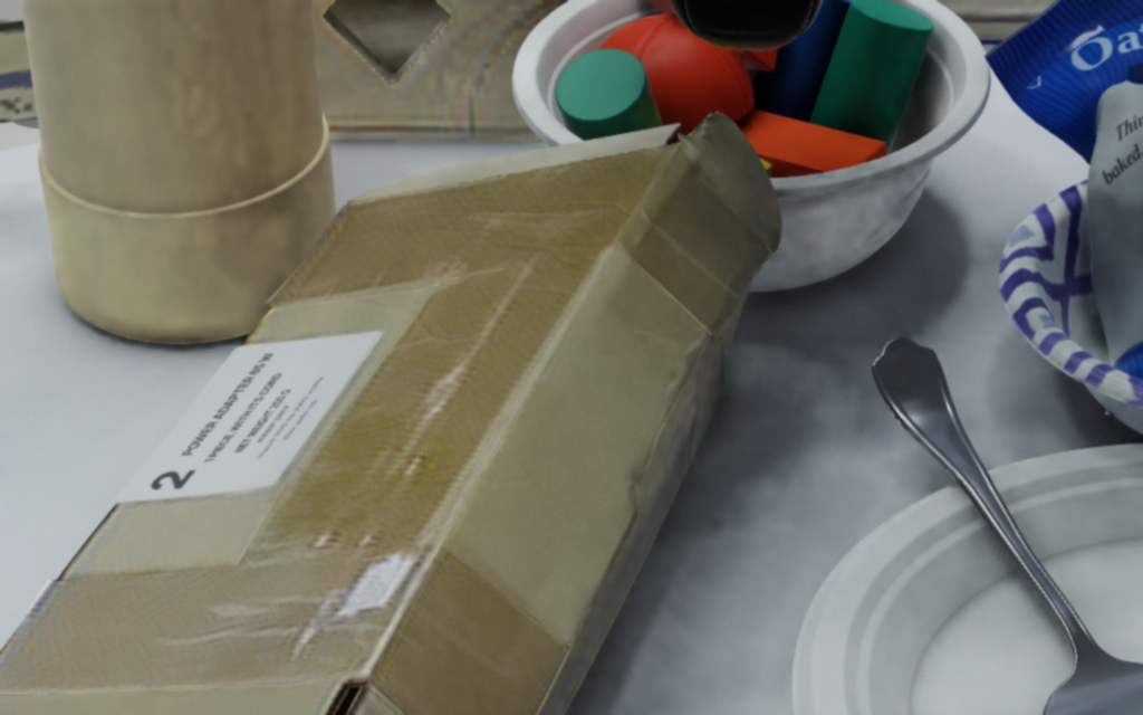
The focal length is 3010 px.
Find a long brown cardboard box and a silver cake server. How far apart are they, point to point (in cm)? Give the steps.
Long brown cardboard box: at (325, 556), depth: about 75.2 cm
Silver cake server: at (1102, 683), depth: about 81.1 cm
Offset across the image: about 20.8 cm
Depth offset = 81.1 - 75.2 = 5.9 cm
Distance = sqrt(offset across the image^2 + depth offset^2) = sqrt(20.8^2 + 5.9^2) = 21.6 cm
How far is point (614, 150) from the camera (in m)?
0.904
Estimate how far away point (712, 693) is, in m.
0.822
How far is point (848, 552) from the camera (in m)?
0.845
